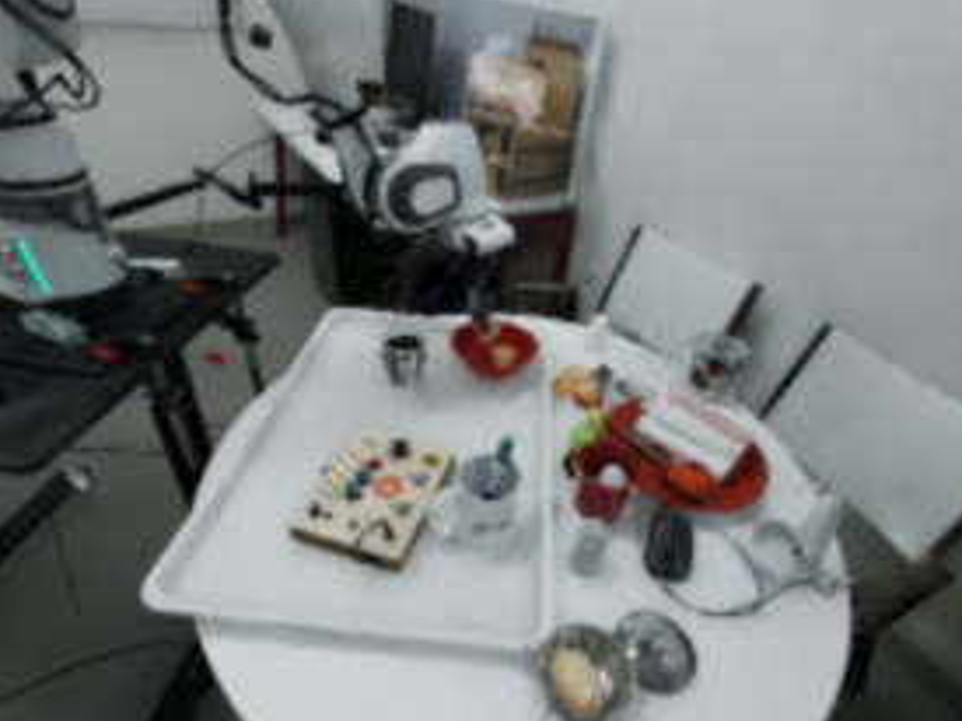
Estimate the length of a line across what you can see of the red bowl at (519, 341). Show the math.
Physical size ≈ 15.7 cm
Edges: (455, 350), (538, 350)
Size in pixels = 538 − 455 = 83 px
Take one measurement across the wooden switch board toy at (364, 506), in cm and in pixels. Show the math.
Physical size ≈ 18.4 cm
Edges: (340, 556), (401, 434)
Size in pixels = √((401 − 340)² + (556 − 434)²) = 136 px
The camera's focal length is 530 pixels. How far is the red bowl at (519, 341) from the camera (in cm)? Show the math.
Distance from the camera = focal length × physical size ÷ size in pixels = 530 × 15.7 ÷ 83 = 100.3 cm
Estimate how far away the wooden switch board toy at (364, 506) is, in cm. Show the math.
Distance from the camera = focal length × physical size ÷ size in pixels = 530 × 18.4 ÷ 136 = 71.7 cm
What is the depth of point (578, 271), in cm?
209.5
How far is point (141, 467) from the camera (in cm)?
166.2
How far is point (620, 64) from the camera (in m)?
1.677
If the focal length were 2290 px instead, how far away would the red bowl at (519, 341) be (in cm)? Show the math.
Distance from the camera = focal length × physical size ÷ size in pixels = 2290 × 15.7 ÷ 83 = 433.2 cm
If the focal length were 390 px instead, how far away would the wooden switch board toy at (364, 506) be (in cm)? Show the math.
Distance from the camera = focal length × physical size ÷ size in pixels = 390 × 18.4 ÷ 136 = 52.8 cm
